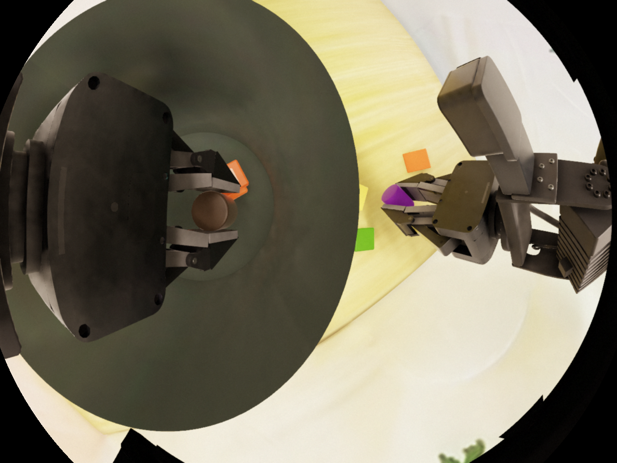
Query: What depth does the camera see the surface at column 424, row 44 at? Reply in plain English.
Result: 31.3 cm, roughly.
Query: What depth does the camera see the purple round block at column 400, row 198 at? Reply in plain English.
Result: 24.7 cm, roughly.
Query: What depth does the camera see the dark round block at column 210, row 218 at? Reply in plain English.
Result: 14.3 cm, roughly.
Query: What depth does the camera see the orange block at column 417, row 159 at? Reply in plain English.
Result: 31.3 cm, roughly.
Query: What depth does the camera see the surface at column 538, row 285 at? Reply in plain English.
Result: 15.3 cm, roughly.
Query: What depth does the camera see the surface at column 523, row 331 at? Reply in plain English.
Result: 13.1 cm, roughly.
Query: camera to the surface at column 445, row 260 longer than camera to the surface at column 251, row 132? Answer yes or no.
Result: yes
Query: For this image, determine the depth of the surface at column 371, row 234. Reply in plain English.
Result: The depth is 29.9 cm.
